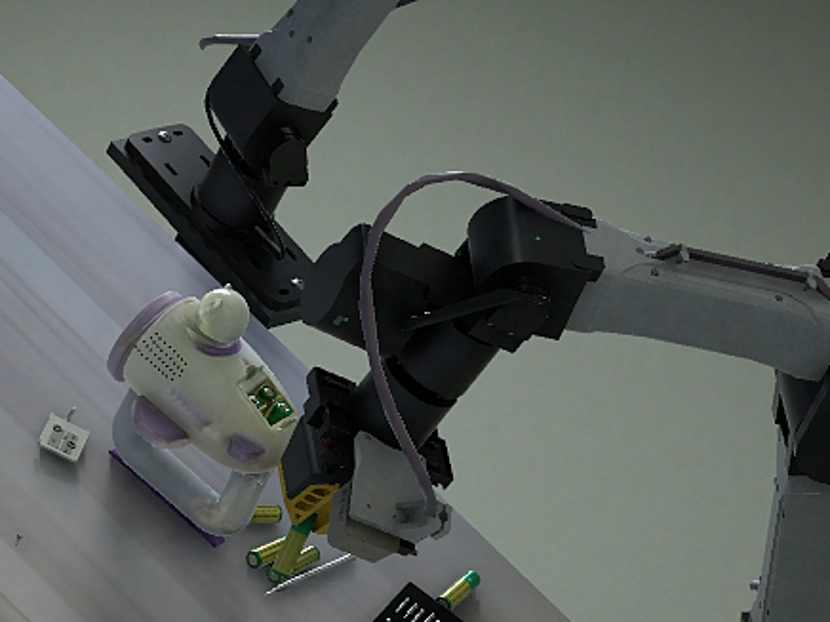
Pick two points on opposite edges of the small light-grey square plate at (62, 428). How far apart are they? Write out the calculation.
Real size ~ 3.0 cm
Opposite edges: (47, 421), (85, 440)
Apparent size = sqrt((85 - 47)**2 + (440 - 421)**2) = 42 px
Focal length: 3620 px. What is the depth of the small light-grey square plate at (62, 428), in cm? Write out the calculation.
Distance from the camera = focal length * real size / apparent size = 3620 * 3.0 / 42 = 258.6 cm
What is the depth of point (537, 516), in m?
4.013
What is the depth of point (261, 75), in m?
2.757
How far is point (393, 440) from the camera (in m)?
2.338
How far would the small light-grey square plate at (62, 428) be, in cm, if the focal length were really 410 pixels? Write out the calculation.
Distance from the camera = focal length * real size / apparent size = 410 * 3.0 / 42 = 29.3 cm
